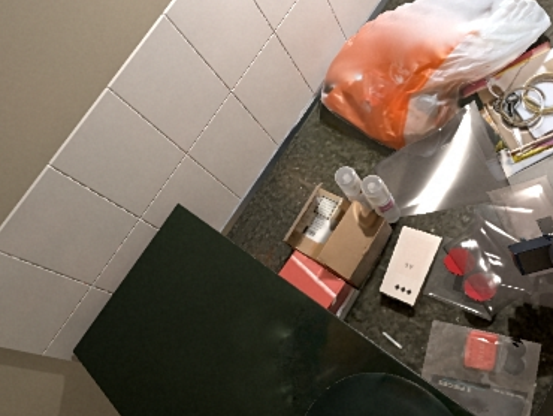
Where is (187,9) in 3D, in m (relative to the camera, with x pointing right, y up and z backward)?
(-0.197, 0.439, -1.054)

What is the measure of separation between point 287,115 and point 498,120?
22.25 inches

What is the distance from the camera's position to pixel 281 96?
142.3cm

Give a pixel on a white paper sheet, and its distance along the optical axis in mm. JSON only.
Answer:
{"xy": [541, 124], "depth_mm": 1218}

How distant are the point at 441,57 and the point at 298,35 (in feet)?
1.27

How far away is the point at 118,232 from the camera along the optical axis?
47.05 inches

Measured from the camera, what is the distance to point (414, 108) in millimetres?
1290

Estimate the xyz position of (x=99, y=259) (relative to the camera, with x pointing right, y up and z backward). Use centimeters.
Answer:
(-43.0, -12.5, -118.8)

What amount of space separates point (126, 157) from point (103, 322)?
16.96 inches

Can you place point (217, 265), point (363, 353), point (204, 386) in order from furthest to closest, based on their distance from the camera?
point (217, 265)
point (204, 386)
point (363, 353)

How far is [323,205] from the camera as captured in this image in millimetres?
1318

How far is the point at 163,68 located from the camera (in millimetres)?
1076

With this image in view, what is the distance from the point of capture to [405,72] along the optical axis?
1.27 m

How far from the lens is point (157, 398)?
110.1 centimetres

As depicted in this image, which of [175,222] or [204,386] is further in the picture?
[175,222]

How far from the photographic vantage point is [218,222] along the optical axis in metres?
1.46

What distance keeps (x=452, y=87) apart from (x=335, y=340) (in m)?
0.72

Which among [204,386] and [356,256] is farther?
[356,256]
